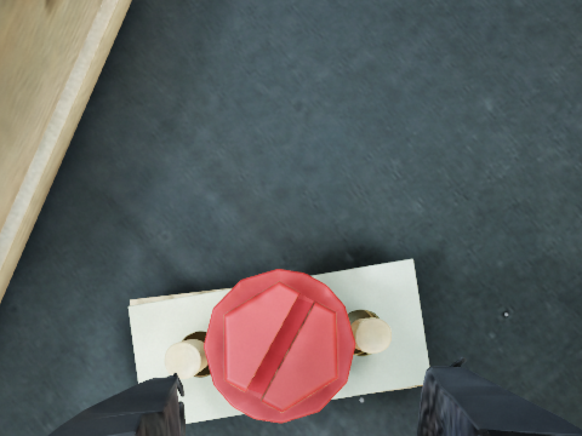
Of the toy screw seen at [294, 343] and the spot at [324, 217], the more remote from the camera is the spot at [324, 217].
Seen from the camera, the spot at [397, 344] lies at a depth of 21 centimeters.
A straight line from the toy screw seen at [294, 343] to the spot at [577, 55] would be 12 centimeters long.
The distance from the camera to the spot at [577, 55] is 24 centimeters.
From the viewpoint of this photo, the spot at [398, 342] is 21 centimeters away.
The camera is separated from the spot at [217, 260] by 23 centimeters.
The distance separating the spot at [371, 311] and the spot at [217, 260] is roughly 5 centimeters.
